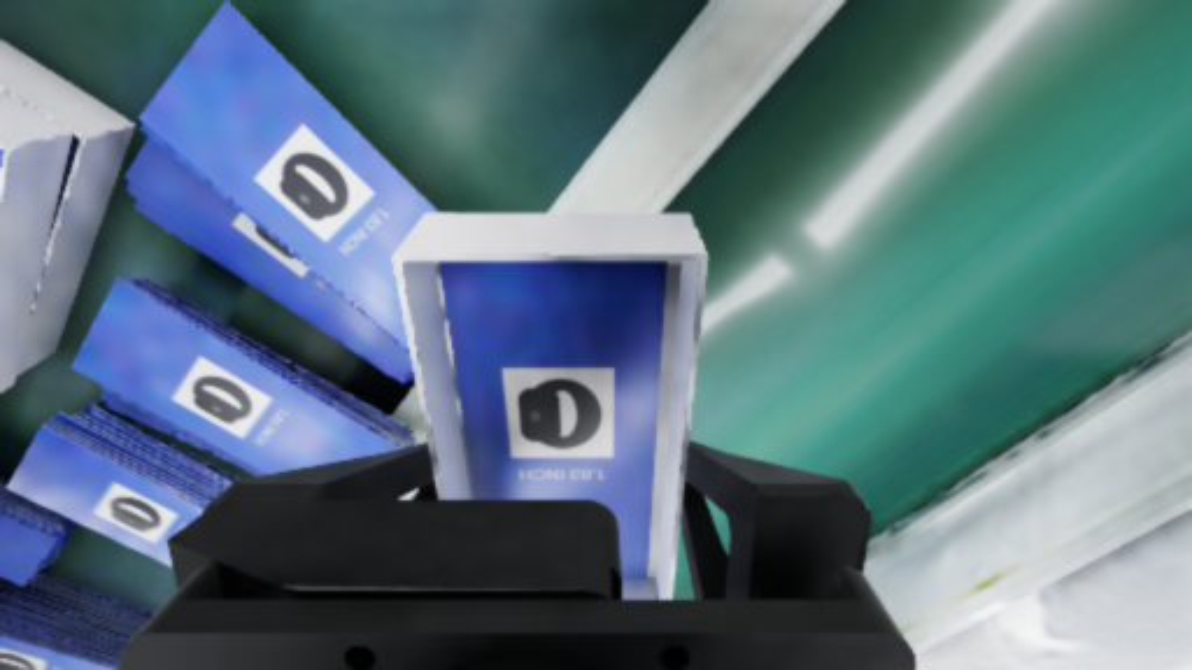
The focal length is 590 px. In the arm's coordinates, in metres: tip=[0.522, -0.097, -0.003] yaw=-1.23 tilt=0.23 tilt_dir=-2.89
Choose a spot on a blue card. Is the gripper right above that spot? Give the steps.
Blue card: pixel (77, 492)
Where the gripper would land: (564, 445)
Error right in the picture ≈ -0.271 m
Error up in the picture ≈ -0.109 m
Picture right, in the arm's axes = (cos(yaw), sin(yaw)) = (cos(-1.23), sin(-1.23)) = (0.334, -0.942)
Picture up, in the arm's axes = (-sin(yaw), cos(yaw)) = (0.942, 0.334)
Move = error right · picture right + error up · picture up = -0.271 · (0.334, -0.942) + (-0.109) · (0.942, 0.334) = (-0.193, 0.219) m
New position = tip + move = (0.522, -0.097) + (-0.193, 0.219) = (0.329, 0.122) m
Length of the move = √((-0.193)² + 0.219²) = 0.292 m
Lined up (within 0.02 m)? 0.292 ≥ 0.02, so no
